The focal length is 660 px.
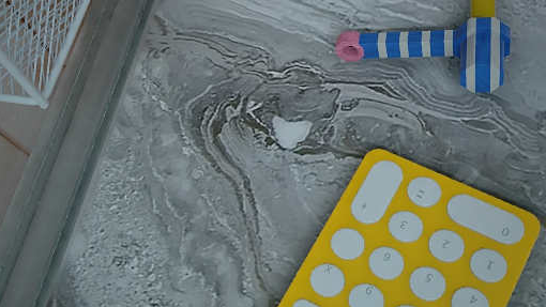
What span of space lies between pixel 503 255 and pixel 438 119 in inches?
3.05

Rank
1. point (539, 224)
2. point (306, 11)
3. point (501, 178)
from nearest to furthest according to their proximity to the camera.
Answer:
point (539, 224) → point (501, 178) → point (306, 11)

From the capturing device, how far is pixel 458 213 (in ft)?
0.971

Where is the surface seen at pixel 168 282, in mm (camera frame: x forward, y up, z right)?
(322, -63, -51)

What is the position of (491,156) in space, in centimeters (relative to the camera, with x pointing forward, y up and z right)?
(31.7, -0.2, 10.5)

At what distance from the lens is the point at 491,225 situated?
29.1cm

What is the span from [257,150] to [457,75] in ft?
0.360

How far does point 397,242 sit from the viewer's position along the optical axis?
0.973 ft

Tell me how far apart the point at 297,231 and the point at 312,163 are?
0.037 metres

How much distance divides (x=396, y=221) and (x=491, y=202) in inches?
1.72

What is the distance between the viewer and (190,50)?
14.90 inches

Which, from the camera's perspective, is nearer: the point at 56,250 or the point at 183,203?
the point at 183,203

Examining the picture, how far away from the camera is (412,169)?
12.27 inches

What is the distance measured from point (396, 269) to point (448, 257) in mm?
23

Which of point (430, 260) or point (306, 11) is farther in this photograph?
point (306, 11)

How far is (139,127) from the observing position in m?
0.363

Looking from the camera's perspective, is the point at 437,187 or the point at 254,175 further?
the point at 254,175

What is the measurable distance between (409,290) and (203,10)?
0.203m

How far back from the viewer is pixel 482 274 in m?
0.282

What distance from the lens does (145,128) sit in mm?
362

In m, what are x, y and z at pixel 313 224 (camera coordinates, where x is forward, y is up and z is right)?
(0.320, -0.034, 0.019)

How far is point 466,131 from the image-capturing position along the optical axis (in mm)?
325

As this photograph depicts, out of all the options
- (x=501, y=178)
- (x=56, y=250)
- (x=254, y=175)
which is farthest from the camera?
(x=56, y=250)
